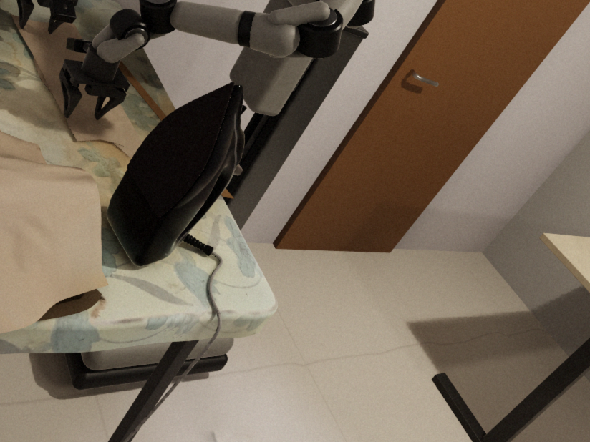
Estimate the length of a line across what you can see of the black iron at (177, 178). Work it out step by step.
True size ≈ 28.6 cm
Endpoints: (146, 265), (210, 91)
Size in the image = √((210 − 146)² + (265 − 91)²) = 185 px
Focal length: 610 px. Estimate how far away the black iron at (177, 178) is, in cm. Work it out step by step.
Distance from the camera = focal length × true size / size in the image = 610 × 28.6 / 185 = 94.3 cm
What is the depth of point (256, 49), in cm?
109.8
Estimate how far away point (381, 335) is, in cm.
273.9
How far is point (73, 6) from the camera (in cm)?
122.3
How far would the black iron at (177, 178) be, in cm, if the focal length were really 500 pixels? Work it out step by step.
Distance from the camera = focal length × true size / size in the image = 500 × 28.6 / 185 = 77.3 cm
